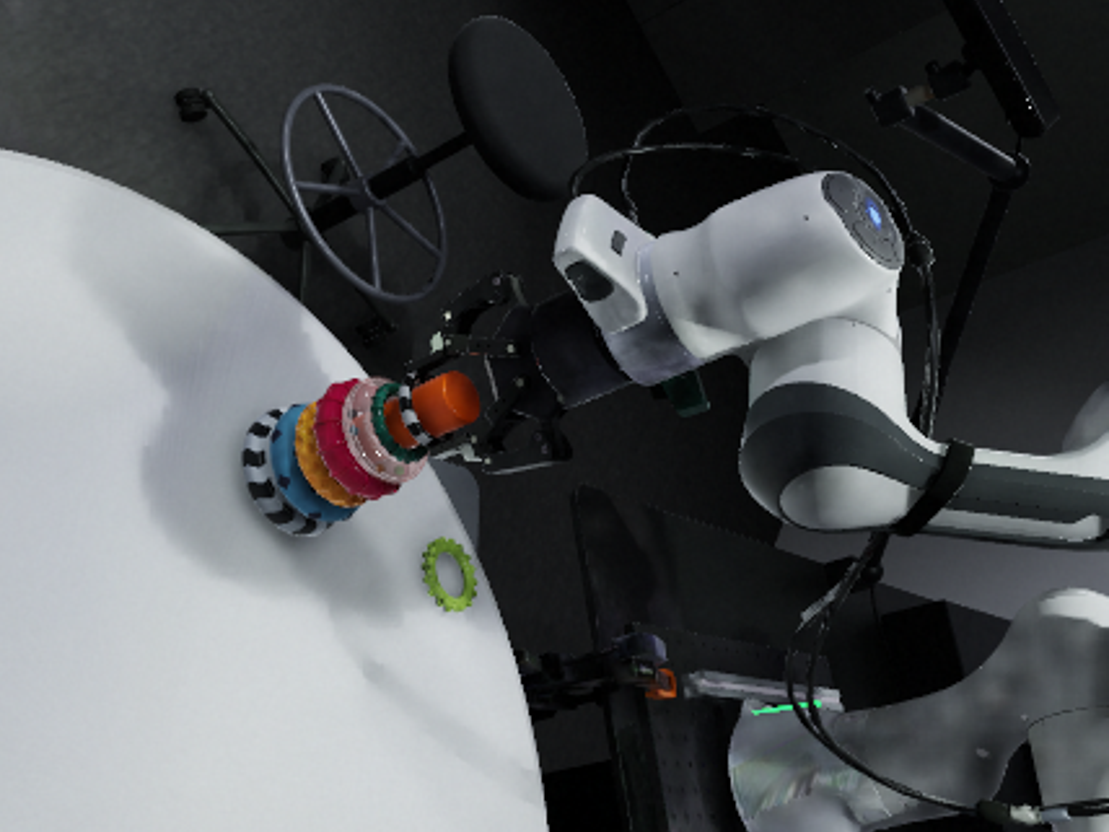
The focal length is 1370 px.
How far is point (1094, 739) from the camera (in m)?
1.165
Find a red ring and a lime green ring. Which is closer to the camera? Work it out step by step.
Red ring: pixel (361, 478), depth ~ 102.4 cm
Lime green ring: pixel (459, 600), depth ~ 121.2 cm
Compare the depths: 102.4 < 121.2
Closer: red ring
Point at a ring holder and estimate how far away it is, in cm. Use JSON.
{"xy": [275, 506], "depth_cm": 105.6}
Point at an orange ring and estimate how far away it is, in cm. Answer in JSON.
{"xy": [330, 491], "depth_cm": 103.6}
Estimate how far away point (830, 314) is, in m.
0.861
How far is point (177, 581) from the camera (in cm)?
98.3
